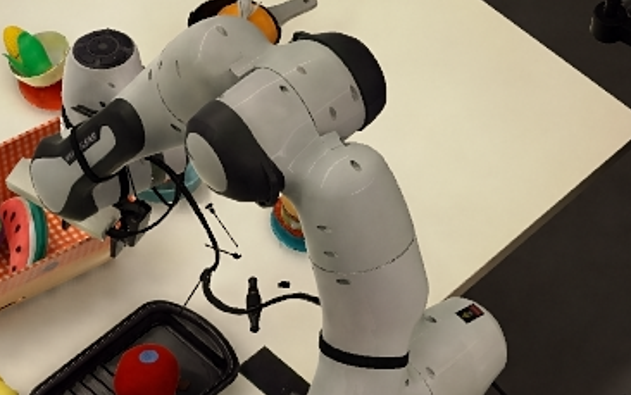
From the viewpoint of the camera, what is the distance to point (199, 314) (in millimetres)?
4358

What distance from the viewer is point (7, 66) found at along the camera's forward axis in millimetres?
4607

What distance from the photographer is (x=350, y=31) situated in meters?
4.683

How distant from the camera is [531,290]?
212.84 inches

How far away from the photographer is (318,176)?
360.5 cm

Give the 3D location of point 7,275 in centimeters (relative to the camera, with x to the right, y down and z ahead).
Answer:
(-37.2, 9.4, 439.4)

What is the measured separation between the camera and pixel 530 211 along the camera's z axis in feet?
14.854

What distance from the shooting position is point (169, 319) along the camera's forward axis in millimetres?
4370

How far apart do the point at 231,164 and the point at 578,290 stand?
74.15 inches

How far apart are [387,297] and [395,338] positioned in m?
0.050

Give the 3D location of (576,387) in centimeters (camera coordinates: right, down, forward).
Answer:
(38.2, 27.7, 530.5)

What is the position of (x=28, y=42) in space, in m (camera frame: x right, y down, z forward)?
(-0.359, -0.194, 4.549)

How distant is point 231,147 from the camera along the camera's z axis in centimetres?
359.4

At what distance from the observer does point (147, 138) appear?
380.9 centimetres
